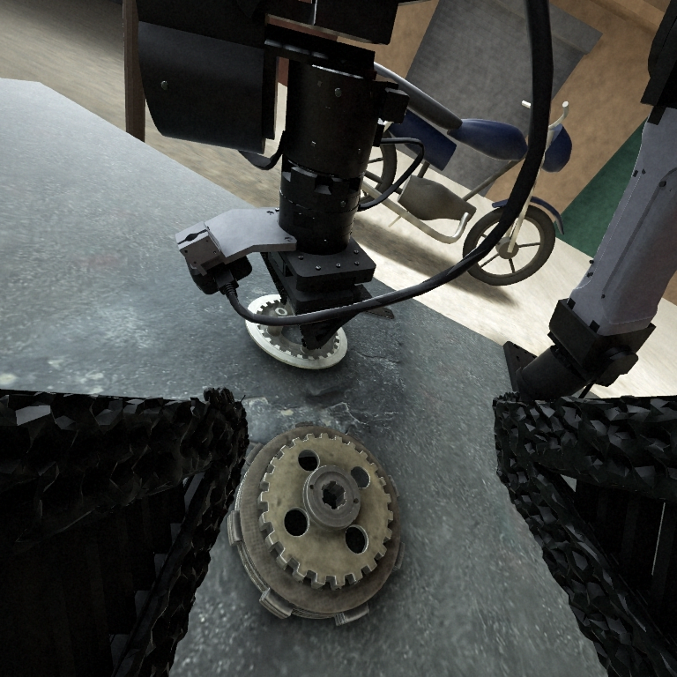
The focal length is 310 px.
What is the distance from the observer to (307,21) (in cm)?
14.6

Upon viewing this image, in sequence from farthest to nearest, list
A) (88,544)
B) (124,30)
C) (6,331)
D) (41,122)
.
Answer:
(124,30), (41,122), (6,331), (88,544)

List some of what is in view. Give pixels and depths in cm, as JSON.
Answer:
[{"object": "clutch hub", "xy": [291, 485], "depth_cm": 19.5}]

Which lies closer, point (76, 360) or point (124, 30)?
point (76, 360)

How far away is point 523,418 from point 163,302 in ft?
1.007

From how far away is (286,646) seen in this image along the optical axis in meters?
0.162

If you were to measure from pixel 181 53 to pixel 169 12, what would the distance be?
0.051 ft

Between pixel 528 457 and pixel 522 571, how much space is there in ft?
0.861

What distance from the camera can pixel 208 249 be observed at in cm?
19.1

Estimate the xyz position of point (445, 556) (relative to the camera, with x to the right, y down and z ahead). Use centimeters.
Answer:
(7.9, 16.1, 22.9)

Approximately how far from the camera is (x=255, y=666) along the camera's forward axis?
153 mm

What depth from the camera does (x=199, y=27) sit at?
0.151 metres

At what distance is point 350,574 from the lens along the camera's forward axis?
0.174m

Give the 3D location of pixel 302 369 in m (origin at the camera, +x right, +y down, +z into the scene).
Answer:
(-0.035, 0.030, 0.303)

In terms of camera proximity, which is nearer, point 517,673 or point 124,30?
point 517,673

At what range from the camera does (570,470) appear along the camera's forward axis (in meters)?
0.054

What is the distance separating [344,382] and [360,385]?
0.058 feet

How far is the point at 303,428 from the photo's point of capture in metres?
0.236
